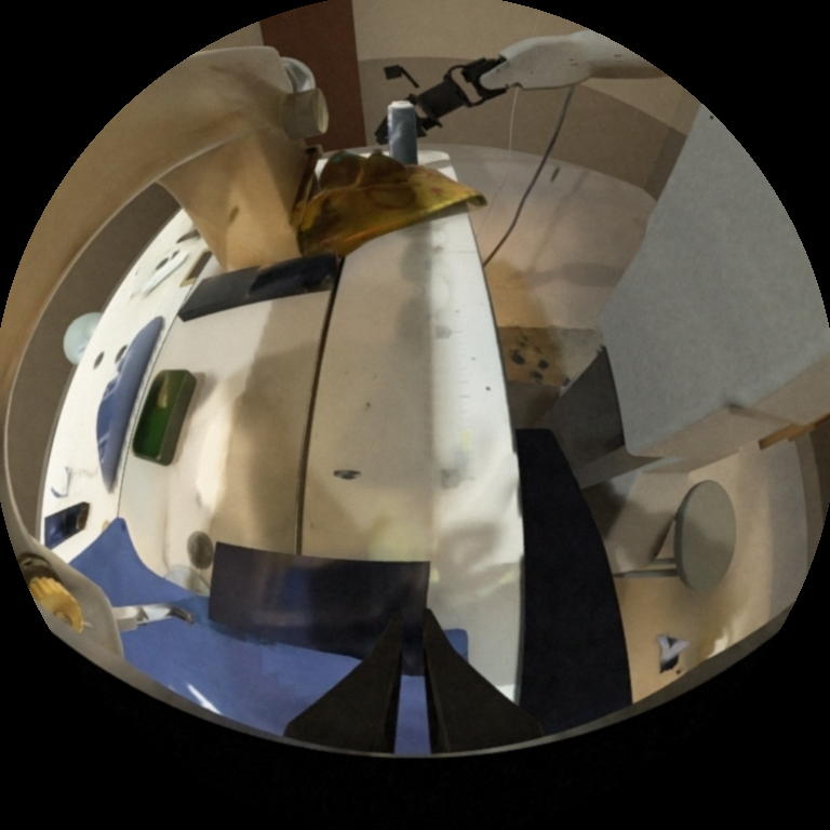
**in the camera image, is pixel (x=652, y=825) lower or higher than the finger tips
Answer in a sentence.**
In the camera image, pixel (x=652, y=825) appears lower than the finger tips.

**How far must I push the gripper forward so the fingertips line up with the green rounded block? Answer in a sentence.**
Along the gripper's pointing direction, the green rounded block lies ahead of the fingertips by 2.5 inches.

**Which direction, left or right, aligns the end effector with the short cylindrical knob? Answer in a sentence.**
The side of the gripper that the short cylindrical knob is on is the left.

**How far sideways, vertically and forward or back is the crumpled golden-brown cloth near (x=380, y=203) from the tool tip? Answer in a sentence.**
The end effector reaches the crumpled golden-brown cloth near (x=380, y=203) with its fingertips after moving 1.2 inches left, 10.4 inches up and 6.3 inches forward.

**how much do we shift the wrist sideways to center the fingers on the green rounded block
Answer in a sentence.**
The left/right gap between the gripper fingers and the green rounded block measures 7.2 inches left.

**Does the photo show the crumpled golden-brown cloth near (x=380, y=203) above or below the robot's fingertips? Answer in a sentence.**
In the photo, the crumpled golden-brown cloth near (x=380, y=203) is above the robot's fingertips.

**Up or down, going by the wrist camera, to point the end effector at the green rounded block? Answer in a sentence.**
Pointing the TCP at the green rounded block means moving it in the image up.

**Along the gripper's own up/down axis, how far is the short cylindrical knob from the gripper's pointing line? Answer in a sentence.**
The vertical component of the short cylindrical knob's offset from the gripper axis, in the wrist image, is 12.7 inches up.

